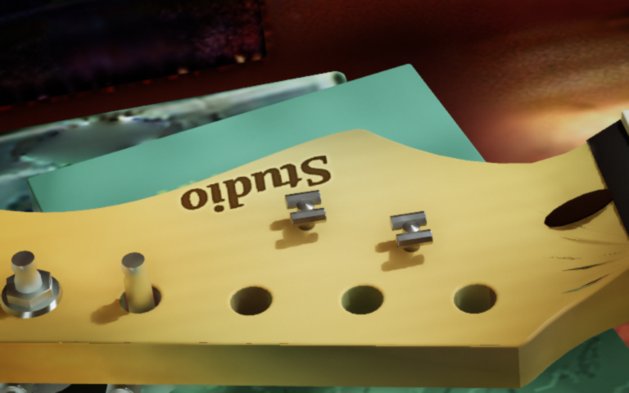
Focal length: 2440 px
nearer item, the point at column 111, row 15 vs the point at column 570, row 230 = point at column 570, row 230
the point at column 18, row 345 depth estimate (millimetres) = 539
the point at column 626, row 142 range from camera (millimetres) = 557
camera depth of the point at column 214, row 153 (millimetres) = 622
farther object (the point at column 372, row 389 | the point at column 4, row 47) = point at column 4, row 47
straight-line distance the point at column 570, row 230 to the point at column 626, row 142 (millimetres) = 26
